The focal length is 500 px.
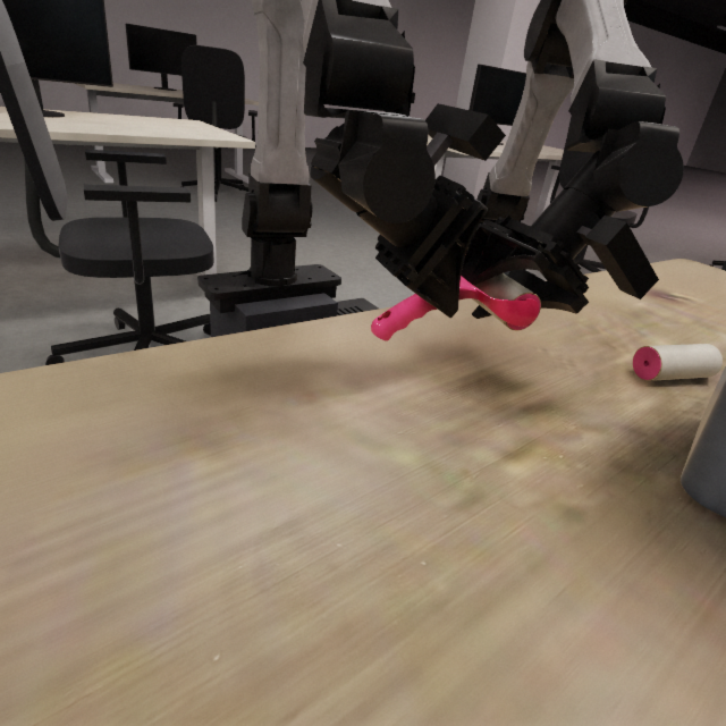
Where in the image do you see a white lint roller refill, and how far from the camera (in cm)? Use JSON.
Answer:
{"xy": [648, 361], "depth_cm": 61.0}

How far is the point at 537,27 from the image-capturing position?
66.3cm

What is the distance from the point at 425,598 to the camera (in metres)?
0.317

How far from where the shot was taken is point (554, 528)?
0.384 metres

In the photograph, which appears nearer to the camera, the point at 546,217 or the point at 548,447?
the point at 548,447

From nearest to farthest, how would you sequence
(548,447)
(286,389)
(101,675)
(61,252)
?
1. (101,675)
2. (548,447)
3. (286,389)
4. (61,252)

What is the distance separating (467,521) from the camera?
379 mm

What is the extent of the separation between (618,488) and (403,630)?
24.6cm

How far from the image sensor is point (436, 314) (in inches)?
28.48

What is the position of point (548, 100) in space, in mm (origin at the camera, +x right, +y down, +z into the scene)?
(267, -378, 722)

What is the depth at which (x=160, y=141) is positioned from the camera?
1949 mm

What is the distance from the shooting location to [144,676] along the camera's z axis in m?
0.258

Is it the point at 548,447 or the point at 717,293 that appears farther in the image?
the point at 717,293

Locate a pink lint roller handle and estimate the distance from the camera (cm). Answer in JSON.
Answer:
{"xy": [505, 309], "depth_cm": 49.8}

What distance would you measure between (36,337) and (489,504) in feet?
6.868

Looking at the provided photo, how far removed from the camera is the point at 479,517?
384mm

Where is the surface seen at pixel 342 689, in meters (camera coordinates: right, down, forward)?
(-0.011, 0.172, 0.264)

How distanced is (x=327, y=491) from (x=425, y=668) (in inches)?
5.69

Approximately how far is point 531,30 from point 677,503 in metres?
0.633
